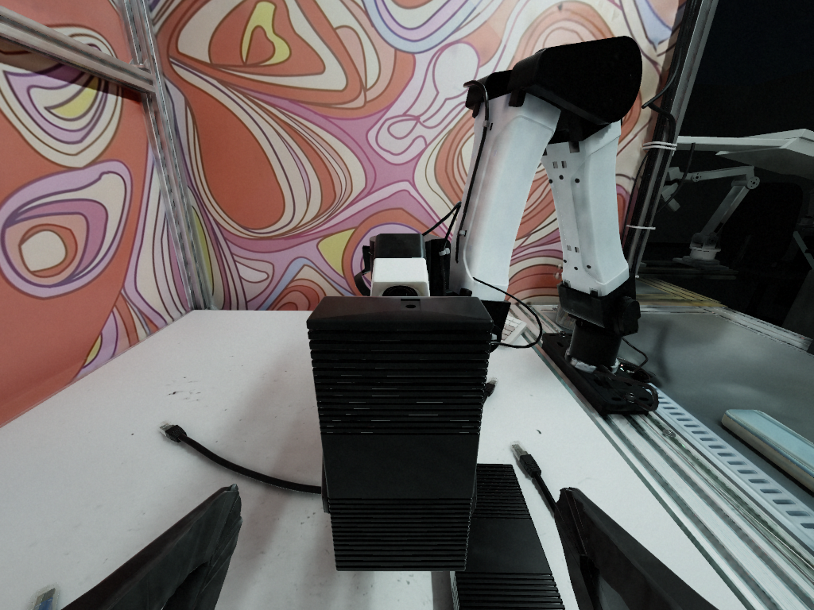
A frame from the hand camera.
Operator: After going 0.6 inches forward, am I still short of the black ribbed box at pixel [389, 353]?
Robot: Yes
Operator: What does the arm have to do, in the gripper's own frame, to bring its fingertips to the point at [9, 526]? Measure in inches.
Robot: Left: 12.7 inches; down: 6.9 inches; forward: 4.3 inches
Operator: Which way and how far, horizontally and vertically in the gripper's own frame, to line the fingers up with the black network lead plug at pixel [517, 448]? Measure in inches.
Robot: Right: 4.8 inches; down: 7.1 inches
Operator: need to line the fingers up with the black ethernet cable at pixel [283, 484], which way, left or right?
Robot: Left
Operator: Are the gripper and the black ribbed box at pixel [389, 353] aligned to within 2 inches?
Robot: Yes
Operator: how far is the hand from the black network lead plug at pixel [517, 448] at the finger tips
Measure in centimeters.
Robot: Approx. 29.1 centimeters
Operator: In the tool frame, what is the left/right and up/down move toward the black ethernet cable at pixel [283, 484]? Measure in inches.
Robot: Left: 4.4 inches; down: 6.9 inches
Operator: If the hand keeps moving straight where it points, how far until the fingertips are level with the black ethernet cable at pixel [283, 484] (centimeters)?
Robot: Approx. 14.7 centimeters
